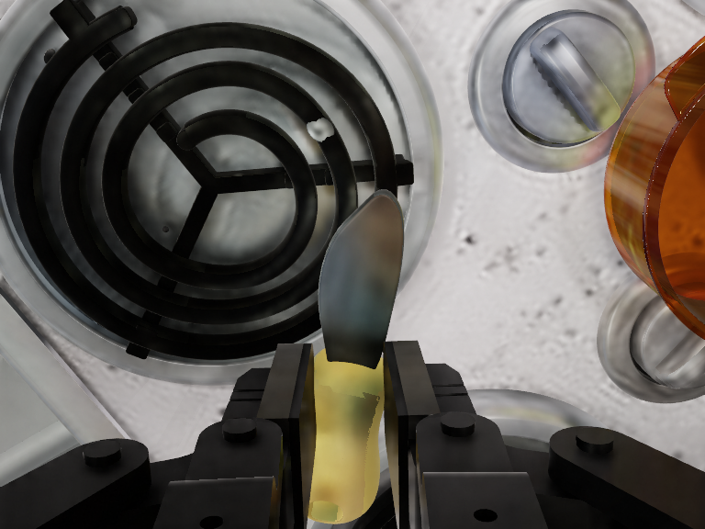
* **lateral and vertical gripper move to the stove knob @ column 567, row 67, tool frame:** 5.8 cm to the right, then 6.3 cm up
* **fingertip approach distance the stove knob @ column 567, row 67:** 7.2 cm
